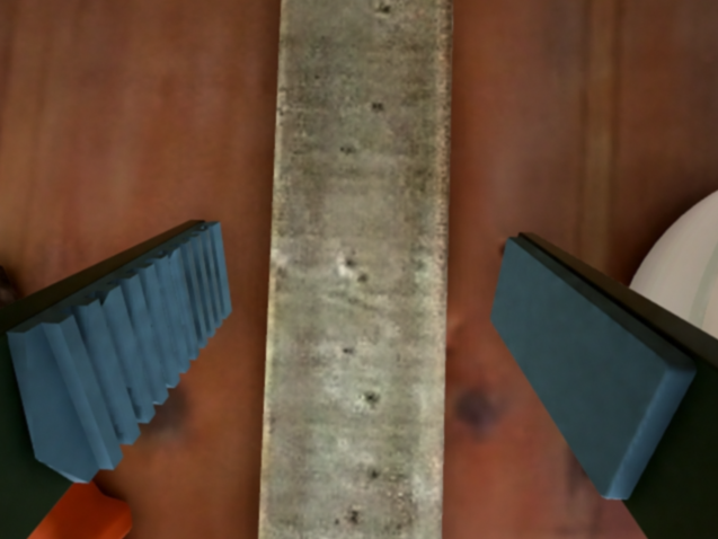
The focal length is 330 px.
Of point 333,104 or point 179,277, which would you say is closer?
point 179,277

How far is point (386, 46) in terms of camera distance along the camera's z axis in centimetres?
9.1

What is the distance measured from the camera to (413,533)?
8.6cm

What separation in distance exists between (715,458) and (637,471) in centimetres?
1.1

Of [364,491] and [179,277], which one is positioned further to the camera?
[364,491]

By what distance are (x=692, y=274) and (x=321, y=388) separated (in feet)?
0.310

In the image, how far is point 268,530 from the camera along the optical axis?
0.086m

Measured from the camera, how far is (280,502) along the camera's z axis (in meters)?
0.086

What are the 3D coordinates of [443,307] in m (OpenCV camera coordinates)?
(0.022, 0.010, 0.088)

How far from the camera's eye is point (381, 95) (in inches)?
3.56

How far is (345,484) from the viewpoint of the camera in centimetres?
8.6

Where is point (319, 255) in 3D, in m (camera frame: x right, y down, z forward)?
(-0.010, -0.004, 0.089)

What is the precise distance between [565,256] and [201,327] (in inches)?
2.93

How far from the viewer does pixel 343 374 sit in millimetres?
88

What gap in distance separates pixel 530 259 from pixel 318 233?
5.1cm

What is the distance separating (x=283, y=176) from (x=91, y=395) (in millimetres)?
64

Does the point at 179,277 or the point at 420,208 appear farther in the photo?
the point at 420,208

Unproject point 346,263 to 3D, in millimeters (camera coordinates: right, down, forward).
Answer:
(-3, -2, 89)

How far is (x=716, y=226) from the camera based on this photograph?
0.266 ft

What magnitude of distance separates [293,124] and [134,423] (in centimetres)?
7.6

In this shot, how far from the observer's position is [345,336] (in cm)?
8.8
